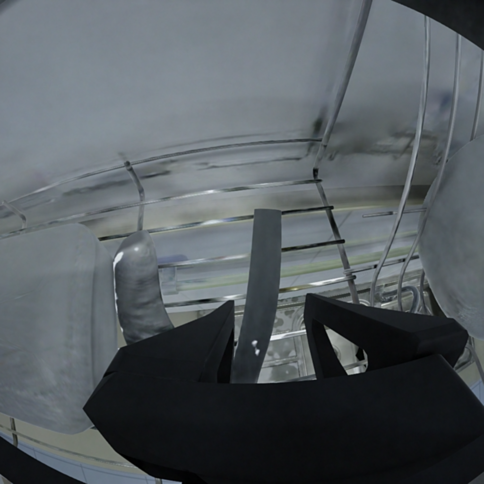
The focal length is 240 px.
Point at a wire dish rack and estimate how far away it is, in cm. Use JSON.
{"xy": [427, 58], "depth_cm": 6.1}
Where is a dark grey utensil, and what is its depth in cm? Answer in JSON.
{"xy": [265, 298], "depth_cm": 13.4}
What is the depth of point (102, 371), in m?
0.092
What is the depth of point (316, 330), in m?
0.099
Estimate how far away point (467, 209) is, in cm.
7.9
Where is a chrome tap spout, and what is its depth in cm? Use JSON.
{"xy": [417, 296], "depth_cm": 49.8}
